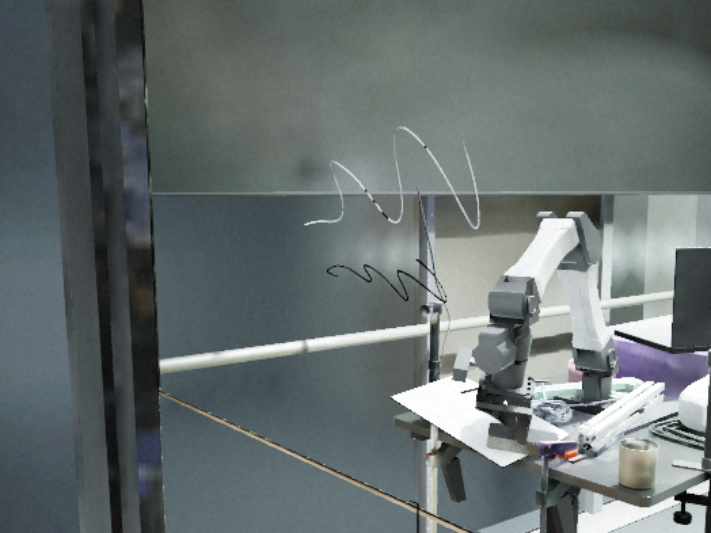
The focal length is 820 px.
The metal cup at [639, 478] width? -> approximately 0.06 meters
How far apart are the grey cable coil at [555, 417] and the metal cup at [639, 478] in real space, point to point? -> approximately 0.37 meters
